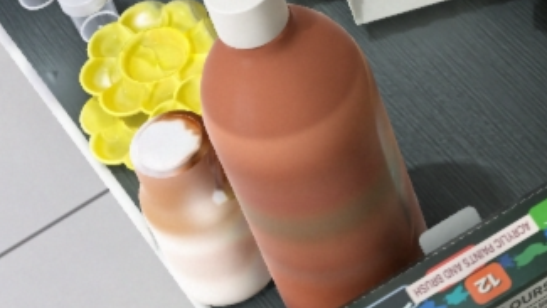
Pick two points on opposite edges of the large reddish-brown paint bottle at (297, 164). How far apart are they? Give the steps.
Real size ~ 7.3 cm
Opposite edges: (234, 193), (390, 123)
Apparent size = sqrt((390 - 234)**2 + (193 - 123)**2) = 171 px
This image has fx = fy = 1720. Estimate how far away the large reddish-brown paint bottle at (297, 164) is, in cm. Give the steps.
Depth = focal length * real size / apparent size = 1720 * 7.3 / 171 = 73.4 cm
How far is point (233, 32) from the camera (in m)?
0.68
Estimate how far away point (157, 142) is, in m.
0.78
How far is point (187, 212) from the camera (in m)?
0.79
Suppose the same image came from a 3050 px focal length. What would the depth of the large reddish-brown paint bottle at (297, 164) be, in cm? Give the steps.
Depth = focal length * real size / apparent size = 3050 * 7.3 / 171 = 130.2 cm
